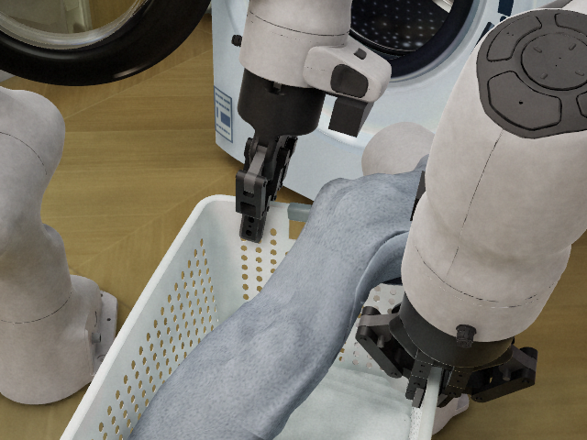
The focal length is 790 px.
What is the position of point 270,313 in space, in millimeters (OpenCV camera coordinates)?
(-18, 74, 621)

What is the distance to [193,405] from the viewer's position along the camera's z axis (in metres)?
0.606

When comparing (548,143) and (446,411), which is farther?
(446,411)

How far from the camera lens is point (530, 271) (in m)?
0.406

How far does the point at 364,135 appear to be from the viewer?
1.267 metres

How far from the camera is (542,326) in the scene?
3.979 ft

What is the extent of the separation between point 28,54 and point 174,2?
0.819 feet

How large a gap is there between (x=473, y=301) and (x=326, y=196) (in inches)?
9.37

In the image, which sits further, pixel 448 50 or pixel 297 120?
pixel 448 50

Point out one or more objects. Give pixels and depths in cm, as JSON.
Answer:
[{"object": "white plastic basket", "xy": [217, 244], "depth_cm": 78.2}]

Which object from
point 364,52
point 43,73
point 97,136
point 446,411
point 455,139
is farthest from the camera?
point 97,136

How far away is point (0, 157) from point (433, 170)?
597 millimetres

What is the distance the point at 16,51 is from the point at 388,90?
0.592 m

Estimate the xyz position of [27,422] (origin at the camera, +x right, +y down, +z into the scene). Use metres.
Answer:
(-0.352, 0.267, 1.045)

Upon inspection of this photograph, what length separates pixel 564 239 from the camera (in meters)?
0.381

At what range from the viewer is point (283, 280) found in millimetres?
633

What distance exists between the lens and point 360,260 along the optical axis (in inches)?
24.03

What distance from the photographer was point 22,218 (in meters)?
0.850
